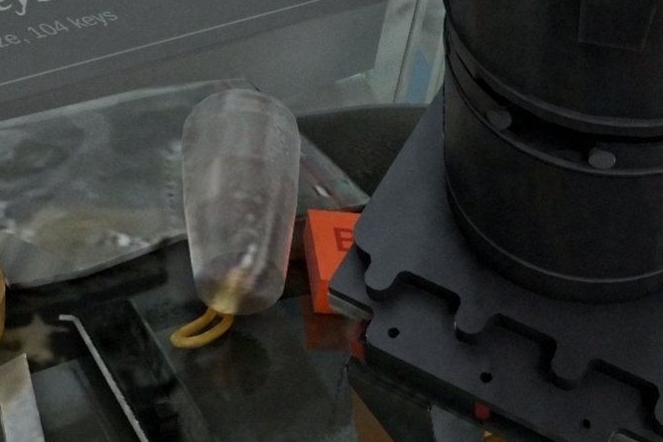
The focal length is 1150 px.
In the actual world, the translucent tapered cylinder at (245, 160) is how far from the long black keycap at (146, 385)? Roughly is fine. Don't use digits.
=> Eight centimetres
Could you tell me the width of the translucent tapered cylinder at (245, 160)? Roughly is fine. Don't use digits.
=> Four centimetres
From where this photo was taken, how far away is the long black keycap at (146, 385)? Roughly is fine. Don't use digits.
=> Thirty-four centimetres
At what distance from the camera does the translucent tapered cylinder at (245, 160) appear? Roughly is fine. Don't use digits.
=> Thirty-eight centimetres
